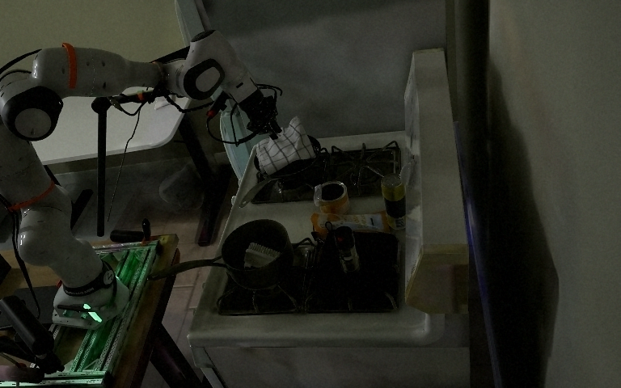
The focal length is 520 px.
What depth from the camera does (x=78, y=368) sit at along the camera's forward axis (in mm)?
1405

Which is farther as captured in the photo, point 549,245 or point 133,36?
point 133,36

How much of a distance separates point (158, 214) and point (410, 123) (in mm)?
2124

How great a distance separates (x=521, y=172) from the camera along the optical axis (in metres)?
1.125

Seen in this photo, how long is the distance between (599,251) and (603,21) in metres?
0.274

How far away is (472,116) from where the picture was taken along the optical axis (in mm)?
2127

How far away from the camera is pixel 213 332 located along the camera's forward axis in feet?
3.933

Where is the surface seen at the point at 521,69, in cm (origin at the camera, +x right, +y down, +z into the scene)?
(42.2, -25.1, 104.1)

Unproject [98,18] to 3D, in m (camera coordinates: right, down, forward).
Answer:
(-1.128, -0.935, 2.758)

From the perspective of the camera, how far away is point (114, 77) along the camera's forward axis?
1168 mm

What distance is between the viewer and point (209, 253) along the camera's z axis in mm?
2748

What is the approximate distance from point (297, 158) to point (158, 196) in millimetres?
1974

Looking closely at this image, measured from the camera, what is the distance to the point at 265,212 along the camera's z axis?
1.501m

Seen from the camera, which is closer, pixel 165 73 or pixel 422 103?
pixel 422 103

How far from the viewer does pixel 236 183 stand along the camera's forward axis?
316.3 cm

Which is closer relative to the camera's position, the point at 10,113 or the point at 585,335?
the point at 585,335

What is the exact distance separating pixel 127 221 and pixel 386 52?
2145mm

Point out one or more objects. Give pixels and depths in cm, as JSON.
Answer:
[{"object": "stove grate", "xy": [399, 154], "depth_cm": 156.3}, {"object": "frying pan", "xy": [290, 177], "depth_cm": 148.8}, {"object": "white checked towel", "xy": [297, 148], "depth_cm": 148.9}, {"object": "pot", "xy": [280, 242], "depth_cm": 131.6}]
